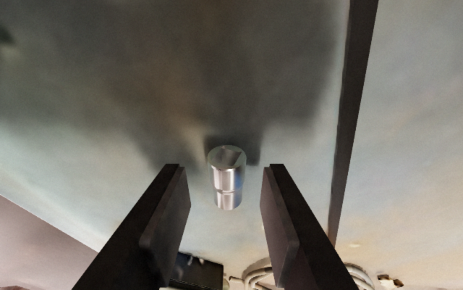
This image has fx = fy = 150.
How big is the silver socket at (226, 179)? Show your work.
Real size ≈ 4.2 cm
Edge pixels: (226, 145), (226, 210)
Size in the image = 210 - 145 = 65 px
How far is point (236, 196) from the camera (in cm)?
9.3
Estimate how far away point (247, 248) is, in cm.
17.2
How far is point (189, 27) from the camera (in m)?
0.063
